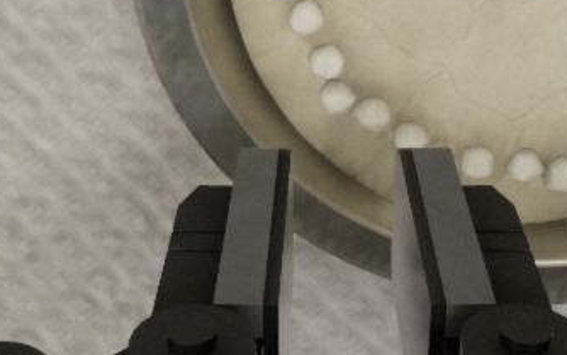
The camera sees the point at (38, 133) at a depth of 24.3 cm.
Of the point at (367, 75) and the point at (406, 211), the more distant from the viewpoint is the point at (367, 75).
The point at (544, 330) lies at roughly 11.0 cm from the camera.
